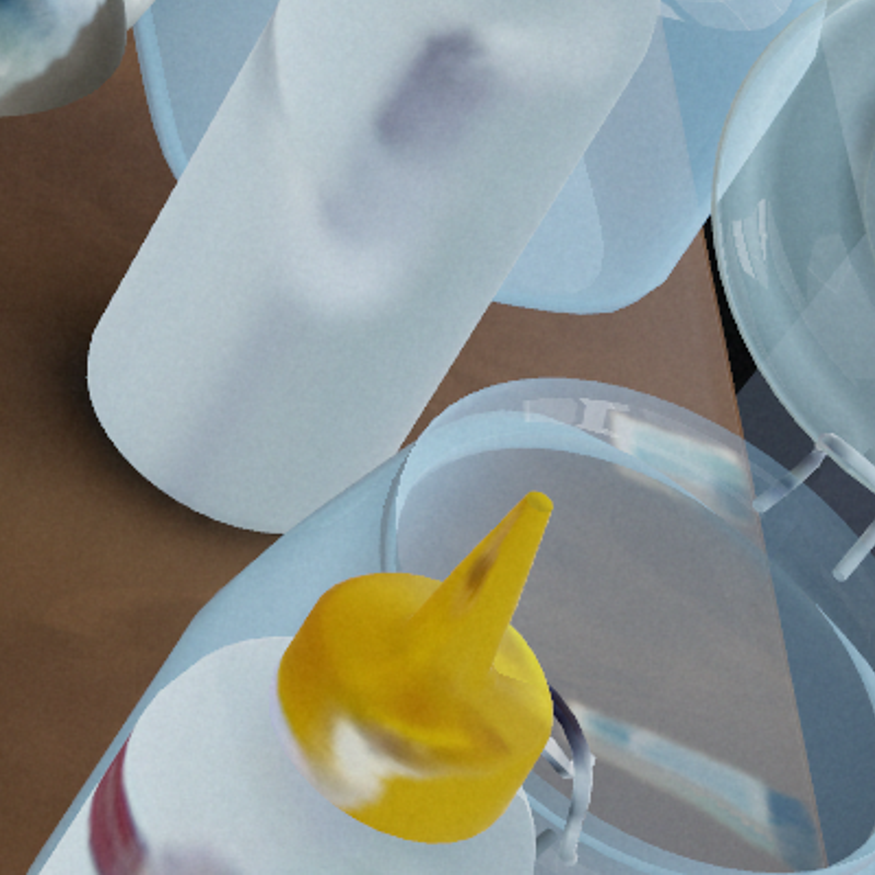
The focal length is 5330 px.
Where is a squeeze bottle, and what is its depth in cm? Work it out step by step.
Location: (357, 222)
Edge pixels: (224, 100), (507, 277)
Span in the image = √((507 - 224)² + (277 - 100)²) = 334 px
Physical span ≈ 5.4 cm
Depth = focal length · physical span / span in the image = 5330 · 5.4 / 334 = 86.2 cm
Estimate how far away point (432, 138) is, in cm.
83.8
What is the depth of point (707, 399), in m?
0.976
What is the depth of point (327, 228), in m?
0.853
